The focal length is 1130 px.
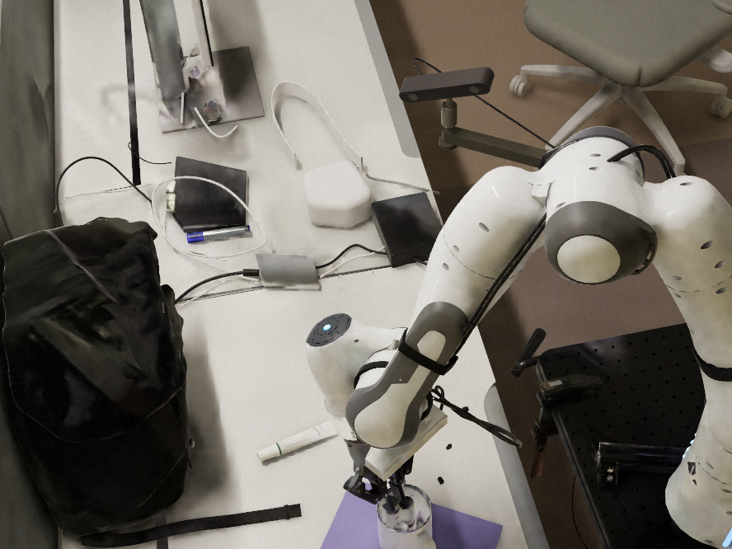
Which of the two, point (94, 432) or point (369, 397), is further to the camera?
point (94, 432)

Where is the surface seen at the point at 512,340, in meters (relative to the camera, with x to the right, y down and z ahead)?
(0.385, 0.175, 2.971)

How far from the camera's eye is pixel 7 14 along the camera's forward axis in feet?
7.209

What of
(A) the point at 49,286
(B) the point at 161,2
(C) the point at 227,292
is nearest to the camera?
(A) the point at 49,286

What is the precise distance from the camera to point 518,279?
311.3 centimetres

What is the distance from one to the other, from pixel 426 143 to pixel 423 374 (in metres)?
2.166

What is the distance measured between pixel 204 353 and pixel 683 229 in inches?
42.04

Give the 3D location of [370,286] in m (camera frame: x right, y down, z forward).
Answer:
(0.009, 0.023, 2.164)

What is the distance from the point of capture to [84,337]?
1.636 m

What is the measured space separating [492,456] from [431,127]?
182.1cm

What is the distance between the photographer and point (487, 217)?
4.267 ft

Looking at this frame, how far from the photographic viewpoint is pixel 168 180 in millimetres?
2325

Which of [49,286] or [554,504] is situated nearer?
[49,286]

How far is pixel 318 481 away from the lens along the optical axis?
1882 millimetres

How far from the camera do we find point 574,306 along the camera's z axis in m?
3.039

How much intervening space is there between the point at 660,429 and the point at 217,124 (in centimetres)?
121.2

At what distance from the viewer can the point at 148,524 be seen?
1.842 meters
